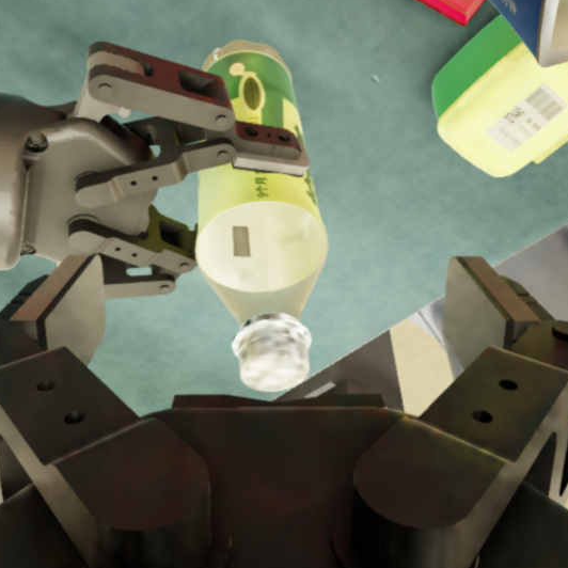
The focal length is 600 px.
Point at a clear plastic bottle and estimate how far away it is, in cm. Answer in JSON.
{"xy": [281, 229], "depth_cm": 25.4}
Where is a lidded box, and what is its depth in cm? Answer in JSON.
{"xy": [497, 96], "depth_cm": 36.5}
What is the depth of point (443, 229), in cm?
52.4
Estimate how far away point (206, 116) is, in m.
0.24
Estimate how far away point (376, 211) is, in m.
0.51
